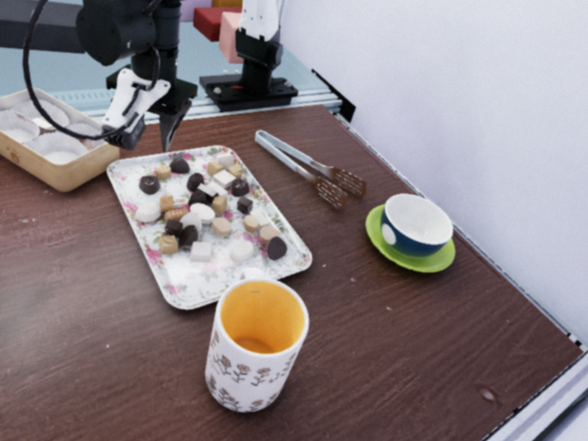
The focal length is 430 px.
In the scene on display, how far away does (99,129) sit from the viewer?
2.249 feet

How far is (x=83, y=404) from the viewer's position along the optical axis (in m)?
0.432

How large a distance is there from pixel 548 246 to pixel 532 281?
0.073 m

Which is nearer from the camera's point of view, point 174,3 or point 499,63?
point 174,3

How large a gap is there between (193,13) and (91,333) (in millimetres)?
928

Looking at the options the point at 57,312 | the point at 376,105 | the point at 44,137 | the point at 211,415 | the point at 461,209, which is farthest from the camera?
the point at 376,105

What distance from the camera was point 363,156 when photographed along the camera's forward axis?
88.6 centimetres

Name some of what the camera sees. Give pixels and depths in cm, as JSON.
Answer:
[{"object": "tan box", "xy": [52, 175], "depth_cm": 60.8}, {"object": "white oval sweet", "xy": [241, 248], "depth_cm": 60.3}, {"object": "white patterned mug", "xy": [260, 345], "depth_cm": 51.3}]

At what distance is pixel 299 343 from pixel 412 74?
0.657 m

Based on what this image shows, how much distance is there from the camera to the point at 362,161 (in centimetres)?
87.1

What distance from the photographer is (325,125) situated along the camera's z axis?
94.2 centimetres

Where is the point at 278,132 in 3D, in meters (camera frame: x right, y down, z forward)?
(-0.032, -0.180, 0.875)

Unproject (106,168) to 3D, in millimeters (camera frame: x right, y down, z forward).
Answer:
(-295, -81, 674)

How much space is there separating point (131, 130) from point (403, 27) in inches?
23.68

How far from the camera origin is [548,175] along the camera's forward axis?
68.2cm

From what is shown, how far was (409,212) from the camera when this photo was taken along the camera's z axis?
725 mm

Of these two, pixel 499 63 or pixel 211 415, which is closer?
pixel 211 415

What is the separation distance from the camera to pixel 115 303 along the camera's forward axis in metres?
0.519
